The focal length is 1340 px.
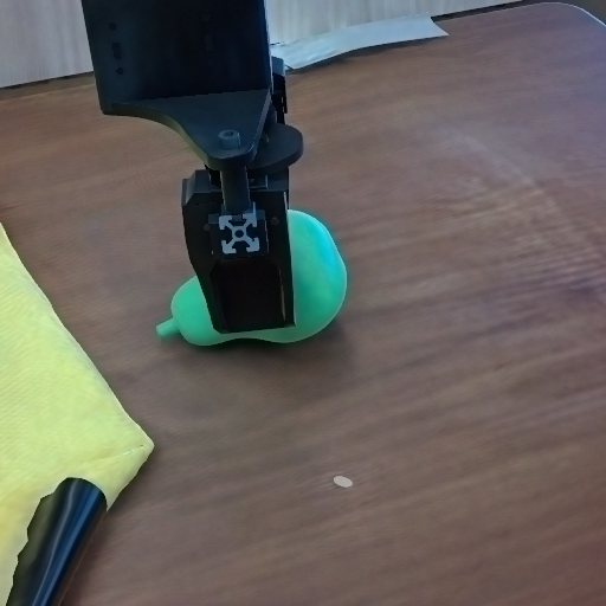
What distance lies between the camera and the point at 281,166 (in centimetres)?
34.1

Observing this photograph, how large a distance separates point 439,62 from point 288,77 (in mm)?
67

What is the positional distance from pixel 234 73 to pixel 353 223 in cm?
13.0

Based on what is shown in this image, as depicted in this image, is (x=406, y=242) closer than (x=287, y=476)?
No

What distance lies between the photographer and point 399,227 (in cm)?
47.0

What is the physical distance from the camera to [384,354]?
1.349ft

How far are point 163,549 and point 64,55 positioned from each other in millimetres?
273

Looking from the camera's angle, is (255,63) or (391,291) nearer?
(255,63)

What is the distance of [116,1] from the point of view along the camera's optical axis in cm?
34.0

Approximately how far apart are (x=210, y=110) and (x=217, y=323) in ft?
0.19

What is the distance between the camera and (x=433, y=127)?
0.53m

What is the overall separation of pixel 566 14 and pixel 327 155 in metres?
0.17

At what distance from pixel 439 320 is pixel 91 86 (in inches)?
8.20

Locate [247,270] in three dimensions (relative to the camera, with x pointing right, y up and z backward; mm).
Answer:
(-15, 9, -365)

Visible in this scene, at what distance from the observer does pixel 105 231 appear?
0.47m

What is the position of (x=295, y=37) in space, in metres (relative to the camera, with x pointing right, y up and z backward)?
(-0.003, 0.117, -0.592)

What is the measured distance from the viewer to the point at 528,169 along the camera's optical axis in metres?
0.50

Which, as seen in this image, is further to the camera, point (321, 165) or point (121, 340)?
point (321, 165)

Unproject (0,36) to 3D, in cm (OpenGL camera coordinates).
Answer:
(-12.1, 10.7, -53.9)

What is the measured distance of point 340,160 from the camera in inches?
20.02

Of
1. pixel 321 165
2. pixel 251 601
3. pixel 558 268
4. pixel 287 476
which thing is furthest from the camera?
pixel 321 165

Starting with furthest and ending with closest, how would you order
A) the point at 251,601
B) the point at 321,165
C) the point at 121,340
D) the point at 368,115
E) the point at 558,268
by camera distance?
the point at 368,115 > the point at 321,165 > the point at 558,268 > the point at 121,340 > the point at 251,601

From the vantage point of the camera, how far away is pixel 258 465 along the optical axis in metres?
0.37
